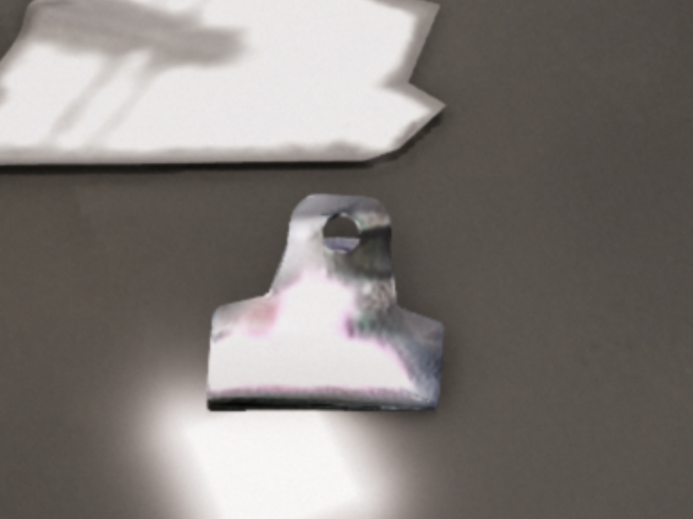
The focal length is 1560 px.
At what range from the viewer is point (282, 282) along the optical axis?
1.979ft

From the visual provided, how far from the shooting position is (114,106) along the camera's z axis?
0.673 metres

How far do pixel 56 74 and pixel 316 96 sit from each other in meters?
0.112

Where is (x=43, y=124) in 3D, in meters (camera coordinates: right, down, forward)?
(-0.127, -0.056, 0.664)

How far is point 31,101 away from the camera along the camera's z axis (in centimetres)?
67.2

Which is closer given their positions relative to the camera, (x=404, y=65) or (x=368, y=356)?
(x=368, y=356)

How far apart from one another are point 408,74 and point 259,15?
0.241 feet

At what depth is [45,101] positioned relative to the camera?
67.2 cm

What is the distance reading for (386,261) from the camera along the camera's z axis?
61.3cm

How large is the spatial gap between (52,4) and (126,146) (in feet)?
0.276

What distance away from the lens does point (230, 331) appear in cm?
59.4

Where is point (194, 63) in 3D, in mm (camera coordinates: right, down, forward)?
(-66, -86, 690)

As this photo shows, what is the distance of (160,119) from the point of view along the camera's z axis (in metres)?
0.671

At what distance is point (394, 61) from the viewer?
2.311 feet

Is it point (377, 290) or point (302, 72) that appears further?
point (302, 72)

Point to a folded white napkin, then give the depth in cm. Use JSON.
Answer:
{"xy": [234, 47], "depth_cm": 69.6}

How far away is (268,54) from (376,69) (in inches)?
1.90

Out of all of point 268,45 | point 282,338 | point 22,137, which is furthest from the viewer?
point 268,45
